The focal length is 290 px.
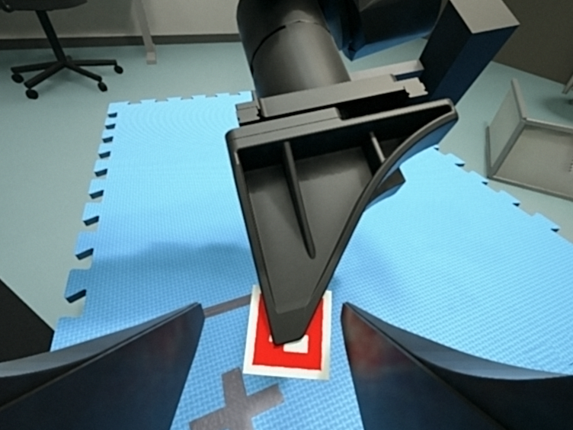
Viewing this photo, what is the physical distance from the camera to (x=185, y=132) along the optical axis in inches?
21.50

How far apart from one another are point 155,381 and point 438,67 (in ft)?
0.640

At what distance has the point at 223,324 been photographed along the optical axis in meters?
0.260

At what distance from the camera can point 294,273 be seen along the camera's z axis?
116 millimetres

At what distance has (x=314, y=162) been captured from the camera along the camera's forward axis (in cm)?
13.1

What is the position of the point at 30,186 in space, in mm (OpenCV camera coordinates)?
(-1060, -118, 1190)

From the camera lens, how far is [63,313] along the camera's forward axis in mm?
785

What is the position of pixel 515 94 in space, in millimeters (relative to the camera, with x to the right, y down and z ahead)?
(1120, -590, 1386)

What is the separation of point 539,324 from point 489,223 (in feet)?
0.479

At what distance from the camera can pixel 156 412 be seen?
3.27 inches

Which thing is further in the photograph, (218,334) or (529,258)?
(529,258)

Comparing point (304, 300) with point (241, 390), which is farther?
point (241, 390)

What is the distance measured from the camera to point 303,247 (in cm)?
11.9

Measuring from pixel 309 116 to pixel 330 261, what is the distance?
2.39 inches

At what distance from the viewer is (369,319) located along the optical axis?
0.087 m

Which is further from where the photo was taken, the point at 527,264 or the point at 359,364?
the point at 527,264

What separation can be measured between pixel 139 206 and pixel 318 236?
13.10 inches
